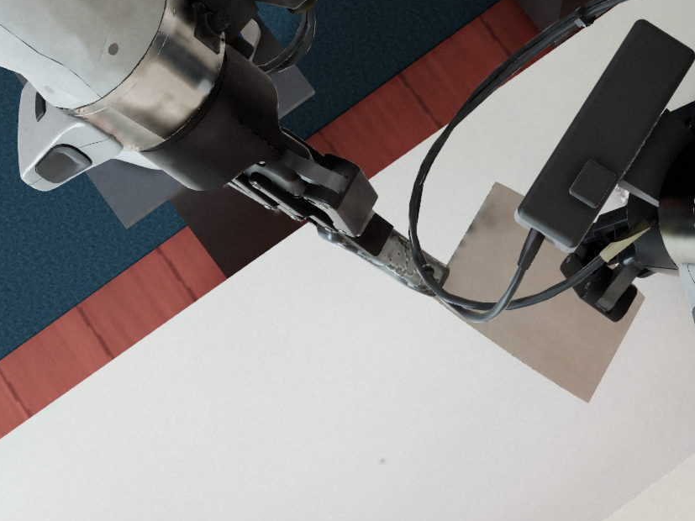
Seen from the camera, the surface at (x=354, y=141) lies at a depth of 2.4 m.
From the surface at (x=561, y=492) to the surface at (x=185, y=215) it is 0.6 m.
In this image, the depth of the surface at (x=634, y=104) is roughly 1.0 m.
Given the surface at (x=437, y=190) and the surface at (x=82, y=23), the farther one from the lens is the surface at (x=437, y=190).
